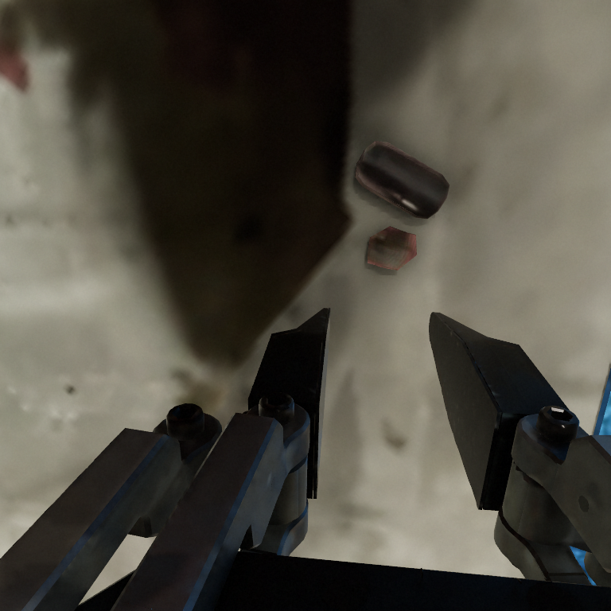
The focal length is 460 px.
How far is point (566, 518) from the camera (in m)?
0.066
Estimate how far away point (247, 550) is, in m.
0.068
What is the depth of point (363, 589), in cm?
4.3
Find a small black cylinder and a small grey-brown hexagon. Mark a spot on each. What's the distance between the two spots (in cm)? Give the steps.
Small black cylinder: at (398, 184), depth ≈ 19.5 cm
Small grey-brown hexagon: at (389, 254), depth ≈ 21.0 cm
Difference across the image ≈ 2.8 cm
Depth difference = 21.0 − 19.5 = 1.5 cm
Straight-line distance = √(difference across the image² + depth difference²) = √(2.8² + 1.5²) = 3.2 cm
